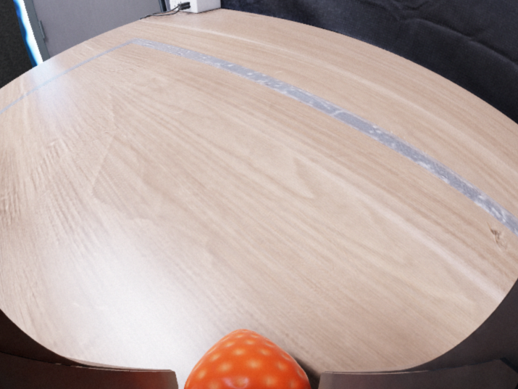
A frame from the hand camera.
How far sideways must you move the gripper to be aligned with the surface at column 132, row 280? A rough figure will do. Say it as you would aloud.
Left: six centimetres
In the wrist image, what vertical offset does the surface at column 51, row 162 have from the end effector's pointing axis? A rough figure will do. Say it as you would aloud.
Up: ten centimetres
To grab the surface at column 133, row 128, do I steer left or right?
Left
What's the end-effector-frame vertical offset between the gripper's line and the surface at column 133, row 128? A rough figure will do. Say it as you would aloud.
Up: twelve centimetres
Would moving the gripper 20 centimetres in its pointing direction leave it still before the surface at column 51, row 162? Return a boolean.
False
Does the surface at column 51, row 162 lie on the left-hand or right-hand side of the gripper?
Left
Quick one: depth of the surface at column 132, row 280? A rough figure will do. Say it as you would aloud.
Thirteen centimetres
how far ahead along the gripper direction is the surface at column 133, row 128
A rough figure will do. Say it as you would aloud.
Fifteen centimetres
